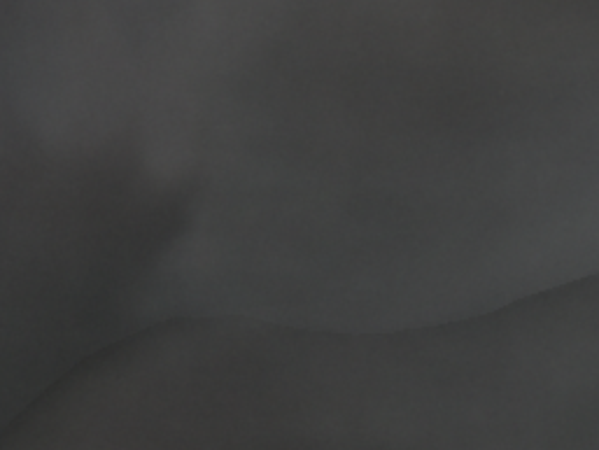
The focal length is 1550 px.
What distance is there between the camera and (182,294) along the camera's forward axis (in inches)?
8.81

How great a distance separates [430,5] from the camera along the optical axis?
0.219 meters

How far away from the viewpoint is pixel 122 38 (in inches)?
8.72

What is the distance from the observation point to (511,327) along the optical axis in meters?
0.219

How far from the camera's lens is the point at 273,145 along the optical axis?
222 mm

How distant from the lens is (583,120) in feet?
0.695

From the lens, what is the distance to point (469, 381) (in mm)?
218

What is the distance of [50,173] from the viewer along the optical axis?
22.1 cm

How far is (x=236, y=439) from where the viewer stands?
0.721 ft
